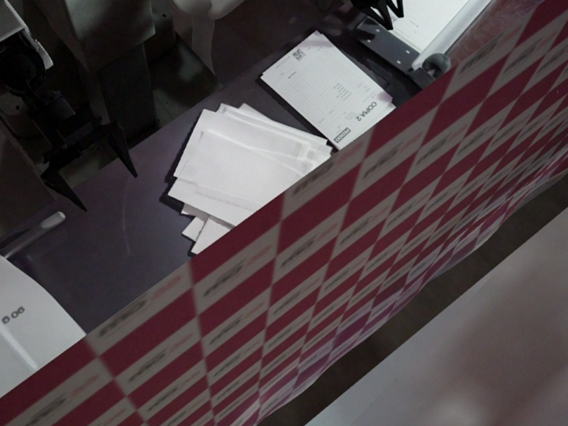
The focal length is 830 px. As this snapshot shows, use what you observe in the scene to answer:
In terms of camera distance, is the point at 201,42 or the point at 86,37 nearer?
the point at 86,37

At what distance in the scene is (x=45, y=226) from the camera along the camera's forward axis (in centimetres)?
135.7

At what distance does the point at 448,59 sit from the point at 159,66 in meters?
0.912

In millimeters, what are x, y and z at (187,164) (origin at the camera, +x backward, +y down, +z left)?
(-1431, -83, 165)

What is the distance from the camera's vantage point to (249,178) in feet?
4.672

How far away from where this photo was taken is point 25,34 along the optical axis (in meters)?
1.230

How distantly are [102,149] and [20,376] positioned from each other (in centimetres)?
89.8

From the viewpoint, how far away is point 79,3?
149.5 centimetres

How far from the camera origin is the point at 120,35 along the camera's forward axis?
1658 millimetres

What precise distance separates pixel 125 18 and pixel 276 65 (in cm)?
33.4

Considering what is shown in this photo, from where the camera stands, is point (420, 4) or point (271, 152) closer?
point (271, 152)

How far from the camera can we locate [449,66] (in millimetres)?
1487

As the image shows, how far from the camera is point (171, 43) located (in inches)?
84.79

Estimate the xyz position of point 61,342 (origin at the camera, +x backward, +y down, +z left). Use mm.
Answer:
(-1279, 200, 343)

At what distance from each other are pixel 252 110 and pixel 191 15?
64.3cm

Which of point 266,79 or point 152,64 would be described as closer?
point 266,79

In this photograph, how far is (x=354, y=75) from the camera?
1.516 metres

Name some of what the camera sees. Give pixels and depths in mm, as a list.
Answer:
- white paper form sheet (322, 104): 1490 mm
